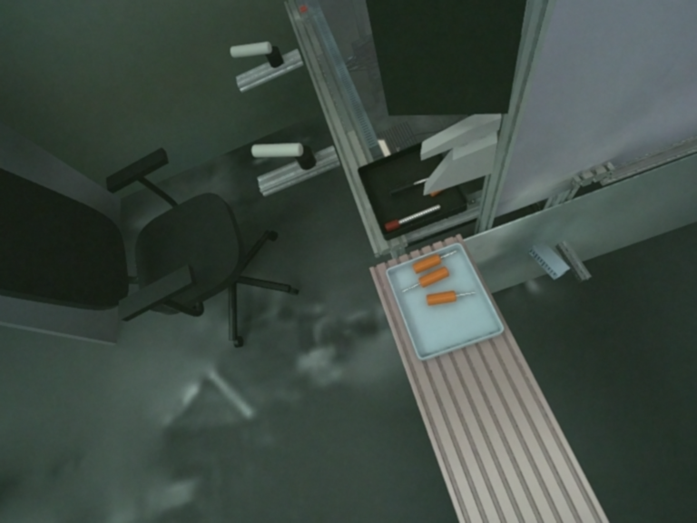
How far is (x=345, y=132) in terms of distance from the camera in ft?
3.500

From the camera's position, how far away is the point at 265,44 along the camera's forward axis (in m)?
1.199

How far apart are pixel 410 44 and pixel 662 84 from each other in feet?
1.875

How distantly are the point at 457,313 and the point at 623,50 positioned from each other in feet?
1.732

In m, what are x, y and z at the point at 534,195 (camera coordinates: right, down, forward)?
(0.470, -0.166, 0.851)

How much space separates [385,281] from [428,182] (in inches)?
13.97

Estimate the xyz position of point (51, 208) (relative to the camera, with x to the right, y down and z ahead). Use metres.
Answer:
(-1.028, -0.184, 1.163)

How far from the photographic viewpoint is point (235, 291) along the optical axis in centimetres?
169.4

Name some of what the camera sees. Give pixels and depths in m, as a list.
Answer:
- pale tray (433, 330): 0.755 m
- orange screwdriver (433, 300): 0.756 m

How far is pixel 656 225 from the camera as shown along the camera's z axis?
125.2cm

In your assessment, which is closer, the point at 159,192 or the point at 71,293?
the point at 71,293

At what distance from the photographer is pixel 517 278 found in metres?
1.353

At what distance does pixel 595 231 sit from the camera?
3.672ft

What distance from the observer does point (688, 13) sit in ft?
1.564

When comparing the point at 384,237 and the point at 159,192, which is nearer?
the point at 384,237

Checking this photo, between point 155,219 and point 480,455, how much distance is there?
4.963 ft

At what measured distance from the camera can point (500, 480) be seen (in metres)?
0.627

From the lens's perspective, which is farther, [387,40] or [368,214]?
[368,214]
